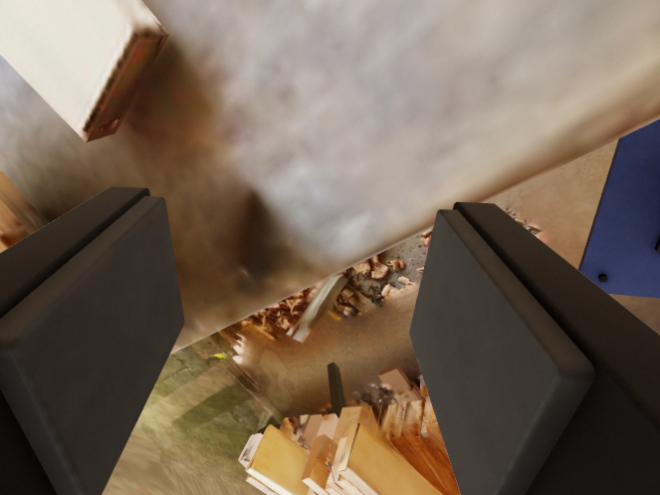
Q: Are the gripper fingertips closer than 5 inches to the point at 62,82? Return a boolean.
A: False
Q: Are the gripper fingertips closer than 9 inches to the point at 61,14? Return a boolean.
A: True
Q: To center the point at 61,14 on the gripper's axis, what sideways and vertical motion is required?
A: Left: 4.5 inches, up: 1.9 inches
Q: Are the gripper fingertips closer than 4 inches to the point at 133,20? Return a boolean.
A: False
